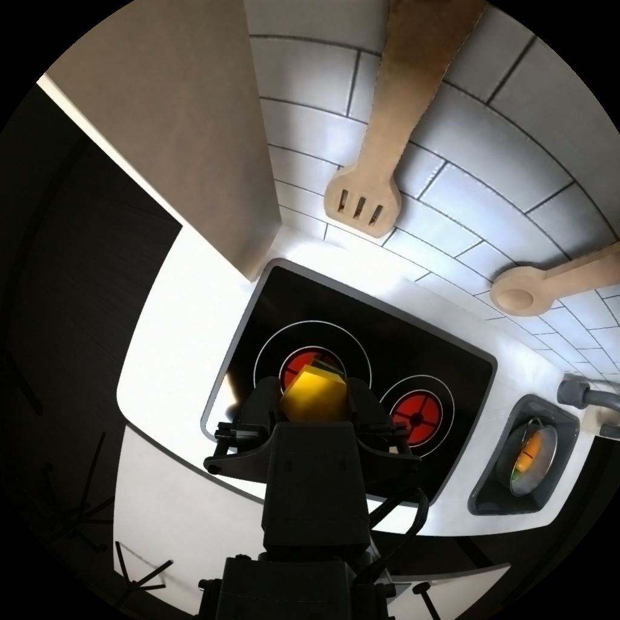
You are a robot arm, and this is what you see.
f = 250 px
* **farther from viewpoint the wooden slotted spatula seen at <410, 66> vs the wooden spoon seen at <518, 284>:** the wooden spoon
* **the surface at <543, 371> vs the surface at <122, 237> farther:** the surface at <122, 237>
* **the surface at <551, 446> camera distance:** 21.7 centimetres
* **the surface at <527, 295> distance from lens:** 10.9 centimetres
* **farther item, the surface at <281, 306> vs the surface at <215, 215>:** the surface at <281, 306>
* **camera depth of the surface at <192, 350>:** 22.1 centimetres
